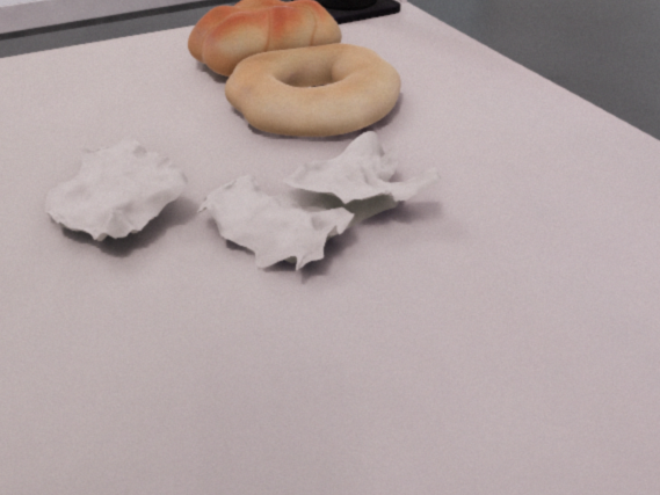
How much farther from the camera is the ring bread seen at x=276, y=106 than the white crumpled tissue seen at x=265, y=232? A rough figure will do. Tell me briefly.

Roughly 0.07 metres farther from the camera.

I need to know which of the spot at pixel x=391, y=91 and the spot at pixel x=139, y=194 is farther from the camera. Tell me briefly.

The farther one is the spot at pixel x=391, y=91.

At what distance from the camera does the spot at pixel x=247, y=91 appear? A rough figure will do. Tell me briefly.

That's 0.37 metres.

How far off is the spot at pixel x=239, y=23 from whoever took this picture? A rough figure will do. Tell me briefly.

I'd say 0.41 metres.

